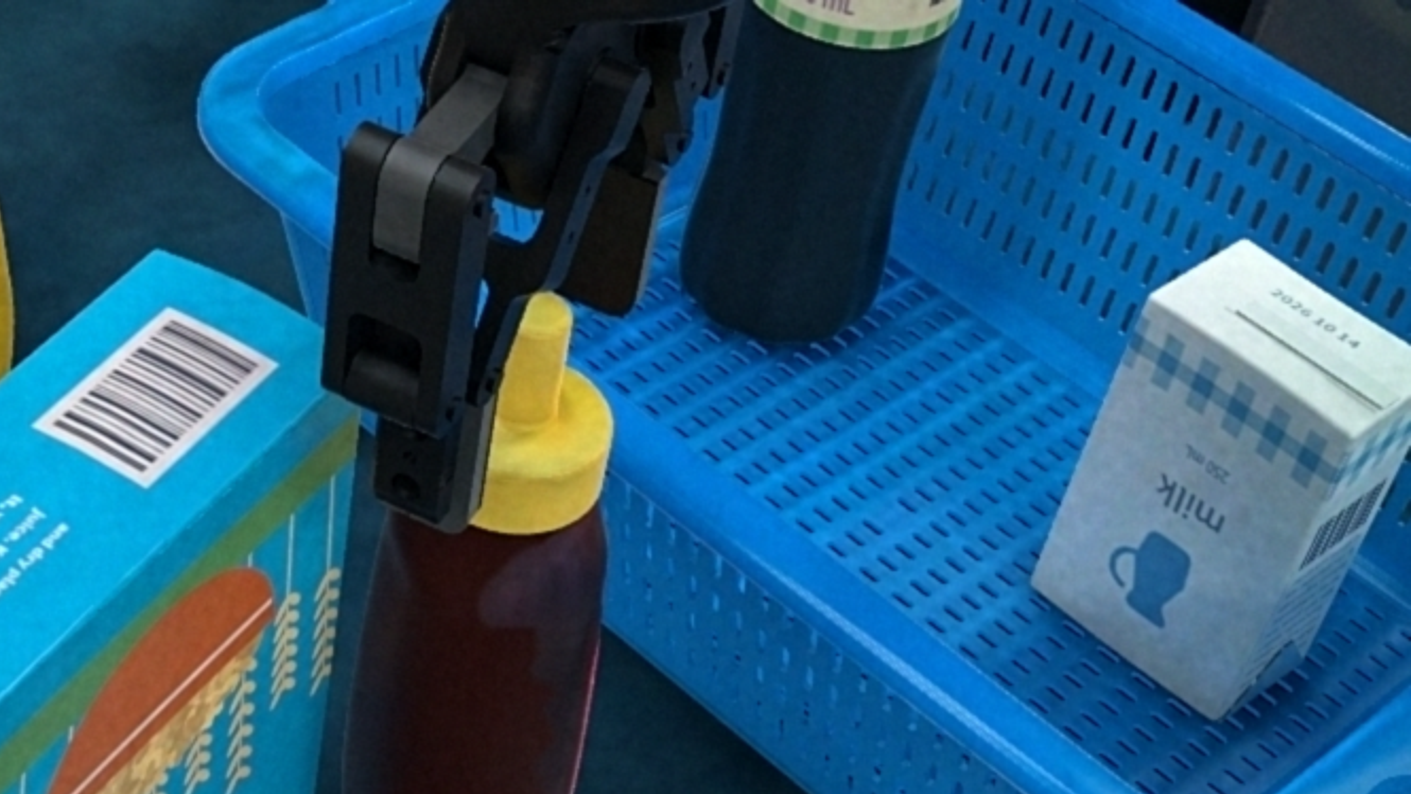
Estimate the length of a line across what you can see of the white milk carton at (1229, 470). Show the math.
Real size ≈ 11.3 cm
Edges: (1135, 665), (1319, 288)
Size in the image = √((1319 − 1135)² + (665 − 288)²) = 420 px
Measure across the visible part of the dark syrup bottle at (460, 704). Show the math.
Real size ≈ 5.8 cm
Edges: (350, 689), (585, 723)
Size in the image = √((585 − 350)² + (723 − 689)²) = 237 px
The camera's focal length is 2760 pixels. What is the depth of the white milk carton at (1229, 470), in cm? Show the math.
Distance = focal length × real size ÷ size in the image = 2760 × 11.3 ÷ 420 = 74.3 cm
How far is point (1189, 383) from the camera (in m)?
0.69
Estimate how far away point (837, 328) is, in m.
0.82
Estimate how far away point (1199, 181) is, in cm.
78.9
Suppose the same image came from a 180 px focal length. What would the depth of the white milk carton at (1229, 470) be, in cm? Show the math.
Distance = focal length × real size ÷ size in the image = 180 × 11.3 ÷ 420 = 4.8 cm
